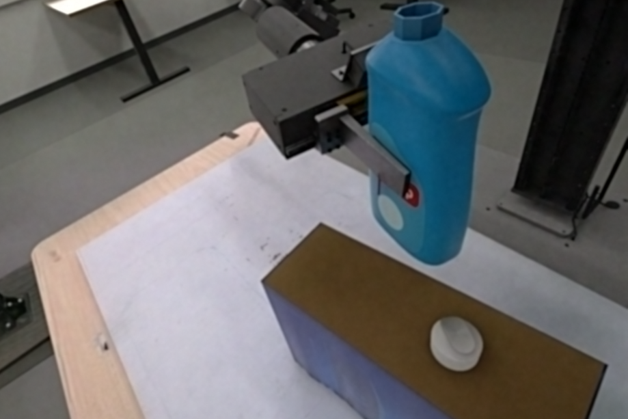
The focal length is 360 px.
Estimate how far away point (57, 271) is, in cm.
68.3
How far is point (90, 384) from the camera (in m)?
0.498
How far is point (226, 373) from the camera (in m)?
0.457
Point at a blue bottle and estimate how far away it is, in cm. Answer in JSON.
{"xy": [414, 61], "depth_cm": 20.2}
